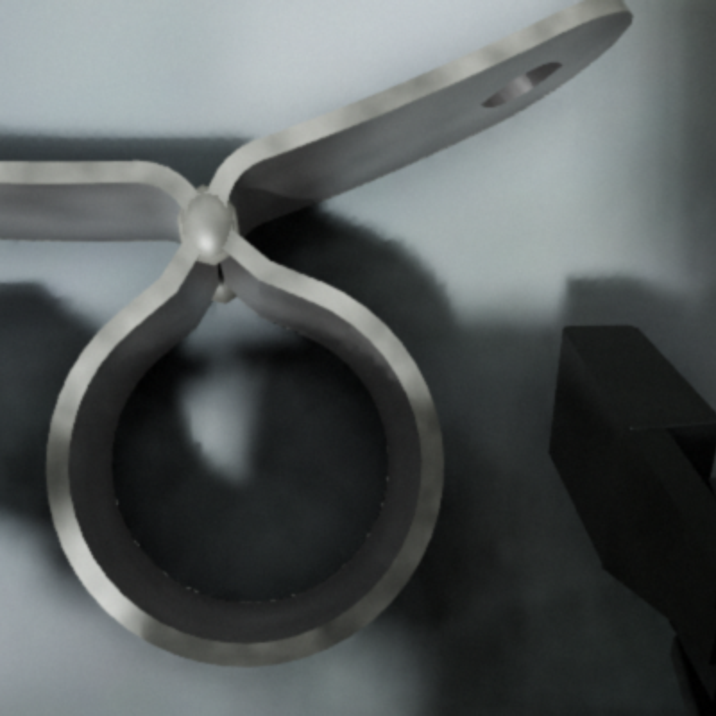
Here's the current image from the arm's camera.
[request] Depth to the point at (x=213, y=373), please. [inches] Roughly is fine.
[reply] It's 4 in away.
